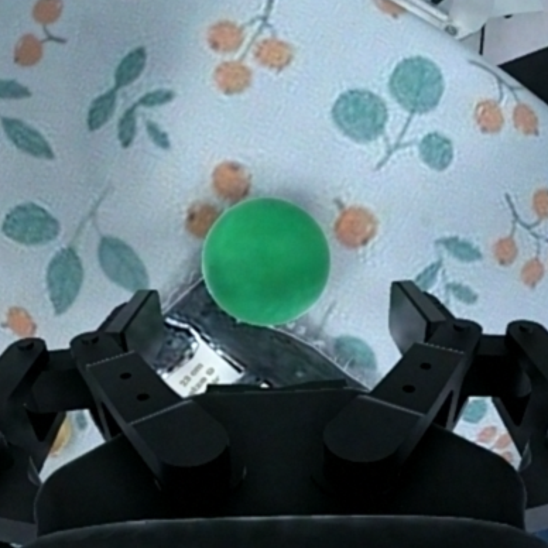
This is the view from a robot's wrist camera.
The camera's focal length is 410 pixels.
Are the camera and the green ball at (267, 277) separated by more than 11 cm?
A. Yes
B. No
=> A
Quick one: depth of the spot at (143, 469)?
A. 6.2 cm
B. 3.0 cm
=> A
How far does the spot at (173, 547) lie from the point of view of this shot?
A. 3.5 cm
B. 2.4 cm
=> B
